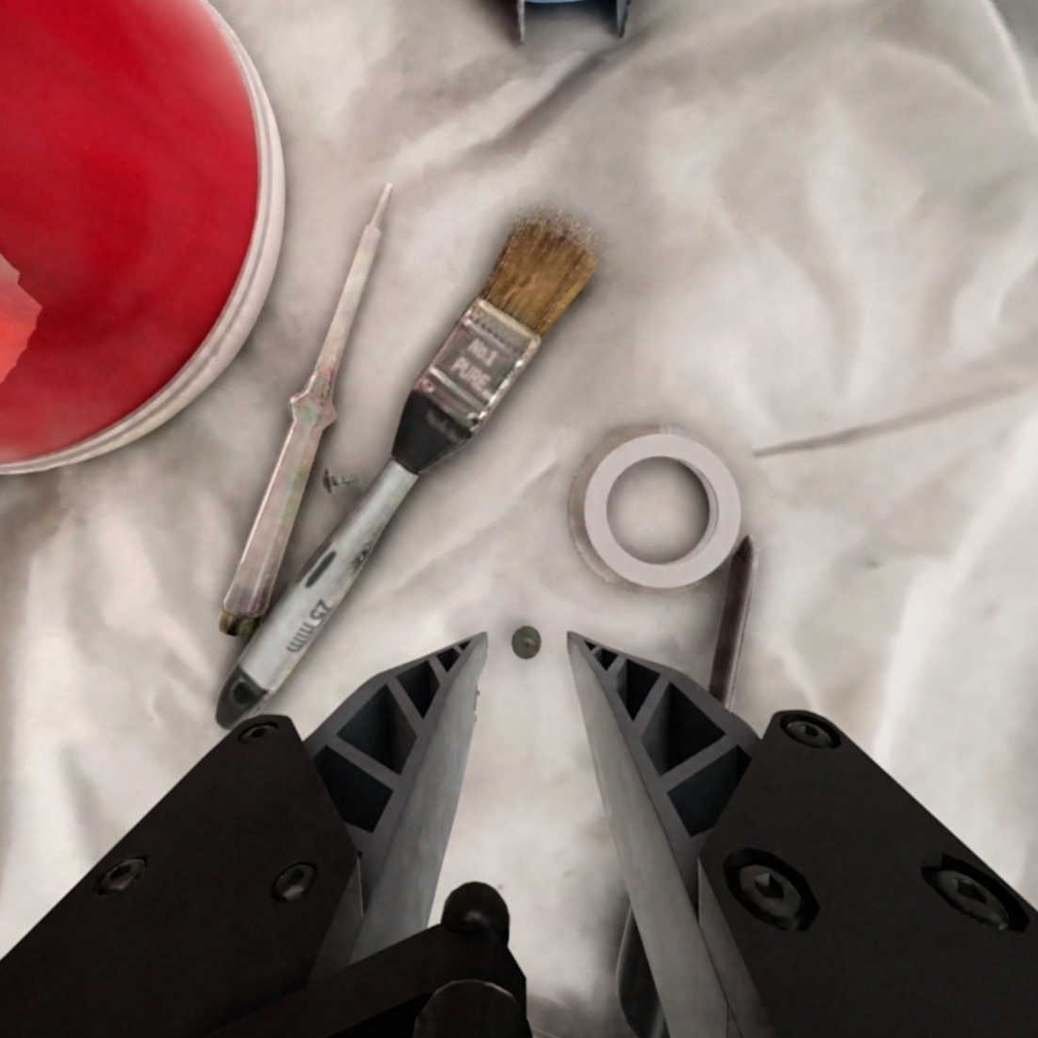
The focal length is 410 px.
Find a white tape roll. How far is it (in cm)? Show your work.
Location: (679, 579)
Endpoints: (567, 510), (742, 510)
Size in pixels = 742 - 567 = 175 px
Real size ≈ 4.7 cm
Depth = focal length · real size / size in pixels = 410 · 4.7 / 175 = 11.0 cm
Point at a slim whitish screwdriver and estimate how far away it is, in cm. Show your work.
Location: (244, 593)
Endpoints: (236, 636), (387, 183)
Size in pixels = √((387 - 236)² + (636 - 183)²) = 478 px
Real size ≈ 14.3 cm
Depth = focal length · real size / size in pixels = 410 · 14.3 / 478 = 12.3 cm
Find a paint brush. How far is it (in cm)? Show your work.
Location: (513, 310)
Endpoints: (295, 665), (576, 214)
Size in pixels = √((576 - 295)² + (665 - 214)²) = 531 px
Real size ≈ 15.6 cm
Depth = focal length · real size / size in pixels = 410 · 15.6 / 531 = 12.0 cm
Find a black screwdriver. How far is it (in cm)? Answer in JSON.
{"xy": [736, 618], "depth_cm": 10.8}
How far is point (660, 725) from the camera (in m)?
0.068
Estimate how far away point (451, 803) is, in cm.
7.0
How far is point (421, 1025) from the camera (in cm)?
1.7
